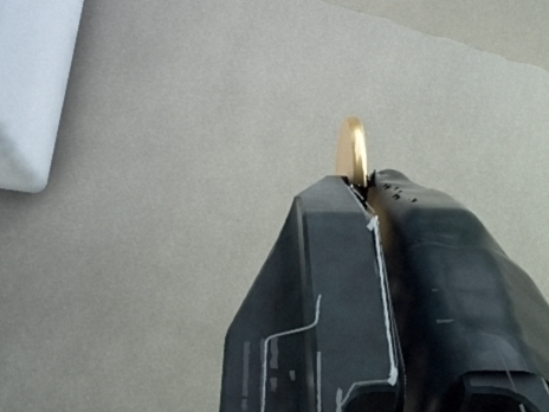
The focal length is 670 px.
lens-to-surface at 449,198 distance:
8.2 cm
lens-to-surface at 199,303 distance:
19.9 cm
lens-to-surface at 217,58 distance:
21.6 cm
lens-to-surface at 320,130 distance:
21.6 cm
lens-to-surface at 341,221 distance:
7.4 cm
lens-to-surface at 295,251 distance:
7.8 cm
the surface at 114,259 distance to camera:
19.8 cm
